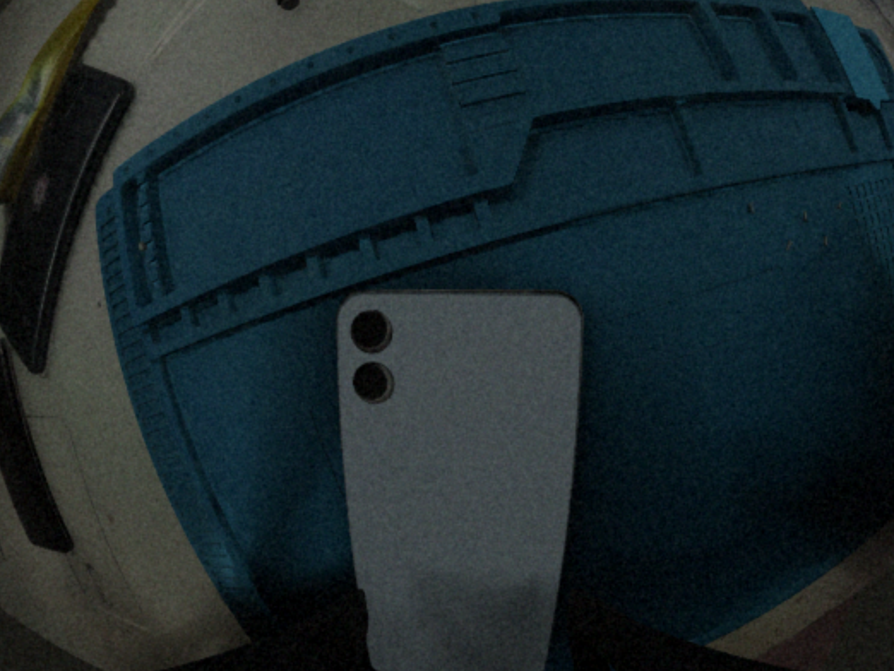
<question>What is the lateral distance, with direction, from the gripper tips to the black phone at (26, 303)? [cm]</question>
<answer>left by 23.6 centimetres</answer>
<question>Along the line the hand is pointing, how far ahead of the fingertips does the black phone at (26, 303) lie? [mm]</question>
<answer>~33 millimetres</answer>
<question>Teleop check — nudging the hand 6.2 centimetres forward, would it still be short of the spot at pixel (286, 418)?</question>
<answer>no</answer>
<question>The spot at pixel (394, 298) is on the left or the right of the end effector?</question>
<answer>left</answer>
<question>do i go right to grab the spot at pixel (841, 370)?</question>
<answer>yes</answer>
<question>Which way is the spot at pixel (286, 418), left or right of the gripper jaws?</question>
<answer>left</answer>
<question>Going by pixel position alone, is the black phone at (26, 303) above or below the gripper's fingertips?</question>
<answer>above</answer>
